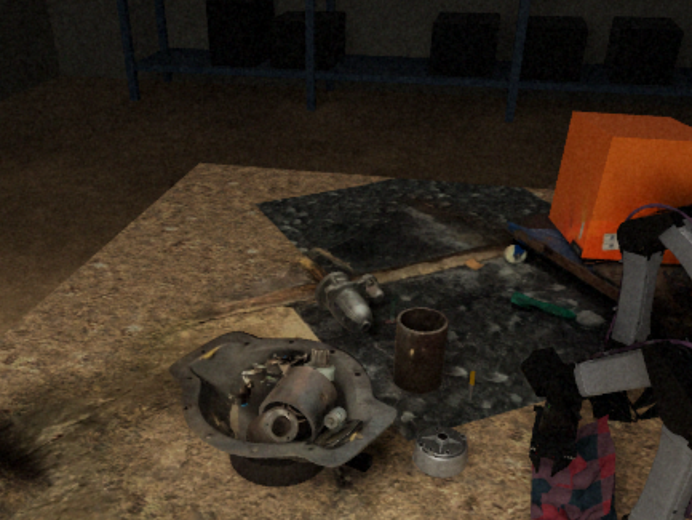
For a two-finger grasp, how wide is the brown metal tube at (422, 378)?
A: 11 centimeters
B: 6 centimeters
A
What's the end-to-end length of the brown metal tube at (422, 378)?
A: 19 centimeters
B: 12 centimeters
A
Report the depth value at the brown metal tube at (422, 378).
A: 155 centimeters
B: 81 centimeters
A
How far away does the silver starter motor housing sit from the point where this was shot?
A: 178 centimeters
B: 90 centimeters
A
